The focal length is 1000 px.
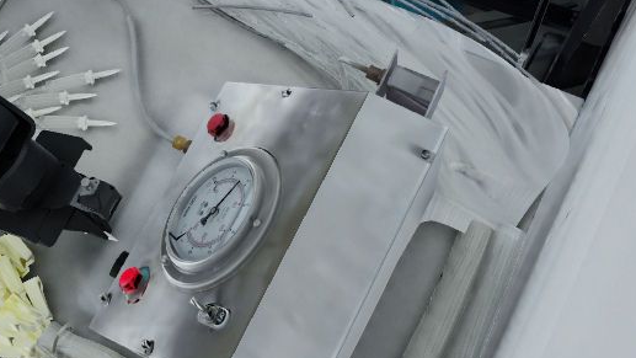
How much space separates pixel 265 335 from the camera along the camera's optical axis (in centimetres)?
73.1

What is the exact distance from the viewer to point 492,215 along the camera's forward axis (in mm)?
940

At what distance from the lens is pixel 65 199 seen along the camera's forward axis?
840 millimetres

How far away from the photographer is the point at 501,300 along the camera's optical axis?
0.913m

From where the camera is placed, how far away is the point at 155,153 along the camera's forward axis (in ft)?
3.262

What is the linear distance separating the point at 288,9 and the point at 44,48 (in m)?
0.259

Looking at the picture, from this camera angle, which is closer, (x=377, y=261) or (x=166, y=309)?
(x=377, y=261)

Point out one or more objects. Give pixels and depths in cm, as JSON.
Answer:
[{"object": "loose tubing", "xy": [247, 6], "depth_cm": 103.0}, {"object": "metal pressure tester", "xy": [315, 239], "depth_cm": 75.1}]

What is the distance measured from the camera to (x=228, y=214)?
0.811 meters

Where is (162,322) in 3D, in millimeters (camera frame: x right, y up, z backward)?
(-124, -116, -801)

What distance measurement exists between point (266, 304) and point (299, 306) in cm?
2.5

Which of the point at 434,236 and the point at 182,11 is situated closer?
the point at 434,236

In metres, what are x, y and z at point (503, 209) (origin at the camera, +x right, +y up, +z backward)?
(0.172, -0.029, -0.944)

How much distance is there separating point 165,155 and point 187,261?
8.51 inches

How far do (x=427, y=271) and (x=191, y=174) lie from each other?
24.0cm

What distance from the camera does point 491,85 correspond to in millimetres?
995

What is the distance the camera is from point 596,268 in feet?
1.514

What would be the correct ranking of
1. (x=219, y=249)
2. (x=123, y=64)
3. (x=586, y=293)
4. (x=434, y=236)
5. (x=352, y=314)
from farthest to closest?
(x=123, y=64) → (x=434, y=236) → (x=219, y=249) → (x=352, y=314) → (x=586, y=293)
